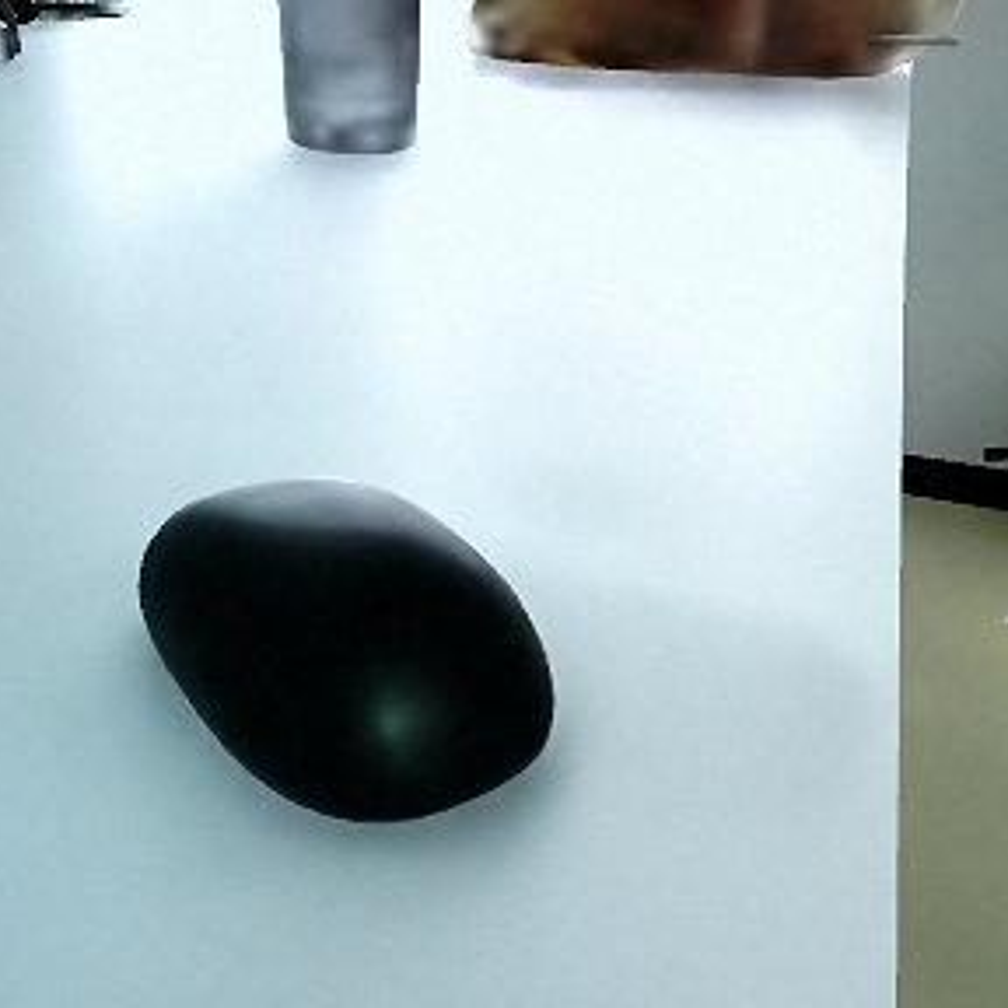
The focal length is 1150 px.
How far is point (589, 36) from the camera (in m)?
0.845
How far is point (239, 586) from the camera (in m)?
0.209
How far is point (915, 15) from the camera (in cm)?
82.6
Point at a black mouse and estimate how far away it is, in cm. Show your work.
Position in the image: (379, 712)
Opposite edges: (213, 735), (476, 553)
Size in pixels = sqrt((476 - 213)^2 + (735 - 553)^2) = 320 px
Physical size ≈ 5.8 cm
Depth = focal length * physical size / size in pixels = 1150 * 5.8 / 320 = 20.8 cm
